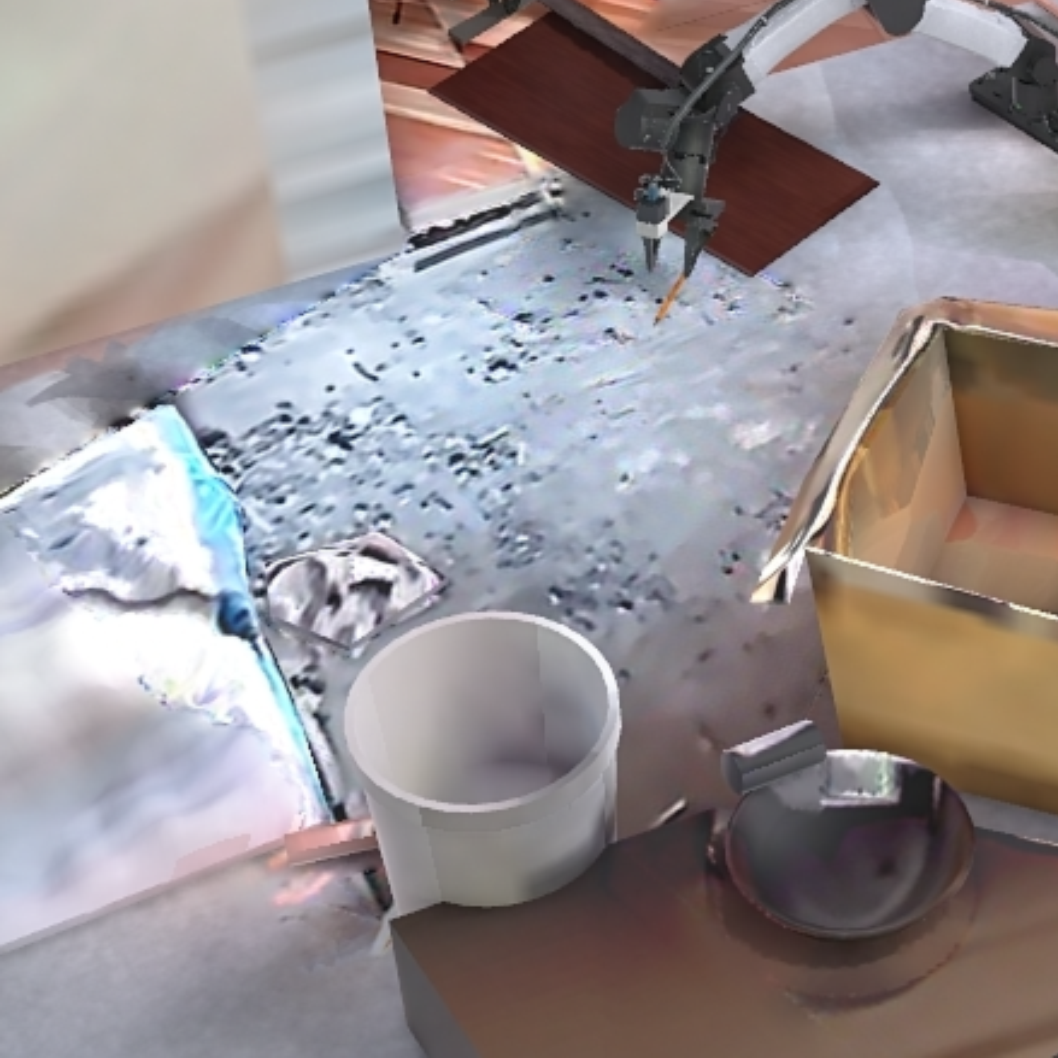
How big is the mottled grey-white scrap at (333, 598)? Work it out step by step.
True size: about 20.0 cm
Edge pixels: (270, 616), (435, 570)
Apparent size = sqrt((435 - 270)^2 + (616 - 570)^2) = 171 px
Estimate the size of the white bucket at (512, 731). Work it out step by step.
True size: about 31.0 cm
Edge pixels: (472, 612), (499, 906)
Apparent size = sqrt((499 - 472)^2 + (906 - 612)^2) = 295 px
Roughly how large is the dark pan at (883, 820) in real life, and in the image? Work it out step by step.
True size: about 25.0 cm
Edge pixels: (740, 802), (958, 887)
Apparent size = sqrt((958 - 740)^2 + (887 - 802)^2) = 234 px
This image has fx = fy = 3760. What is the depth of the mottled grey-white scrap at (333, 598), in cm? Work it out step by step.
Depth = focal length * true size / apparent size = 3760 * 20.0 / 171 = 439.8 cm
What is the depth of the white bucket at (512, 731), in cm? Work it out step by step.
Depth = focal length * true size / apparent size = 3760 * 31.0 / 295 = 395.1 cm
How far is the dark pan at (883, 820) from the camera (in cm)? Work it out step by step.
Depth = focal length * true size / apparent size = 3760 * 25.0 / 234 = 401.7 cm
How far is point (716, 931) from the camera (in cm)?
379.6
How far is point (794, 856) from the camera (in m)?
3.852
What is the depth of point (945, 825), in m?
3.859
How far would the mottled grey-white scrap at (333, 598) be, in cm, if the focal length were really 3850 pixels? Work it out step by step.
Depth = focal length * true size / apparent size = 3850 * 20.0 / 171 = 450.3 cm
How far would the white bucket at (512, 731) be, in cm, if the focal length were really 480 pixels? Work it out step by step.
Depth = focal length * true size / apparent size = 480 * 31.0 / 295 = 50.4 cm
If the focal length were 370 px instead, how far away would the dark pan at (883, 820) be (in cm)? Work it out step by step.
Depth = focal length * true size / apparent size = 370 * 25.0 / 234 = 39.5 cm
